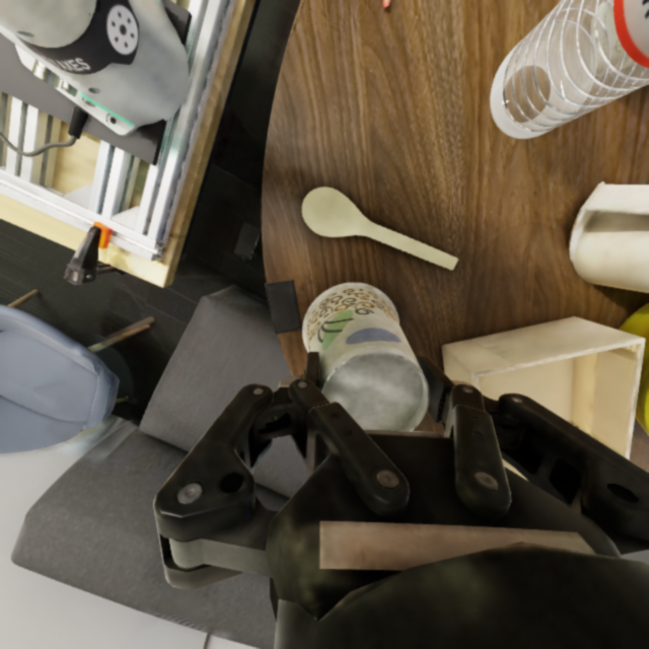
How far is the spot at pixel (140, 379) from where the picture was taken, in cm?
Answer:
142cm
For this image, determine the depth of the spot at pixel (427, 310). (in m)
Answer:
0.26m
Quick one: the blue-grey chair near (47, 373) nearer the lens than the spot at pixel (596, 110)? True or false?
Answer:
False
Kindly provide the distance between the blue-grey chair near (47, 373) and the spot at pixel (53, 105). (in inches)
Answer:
42in
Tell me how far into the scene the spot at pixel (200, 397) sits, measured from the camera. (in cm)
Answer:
103cm
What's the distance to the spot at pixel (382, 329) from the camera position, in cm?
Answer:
16cm
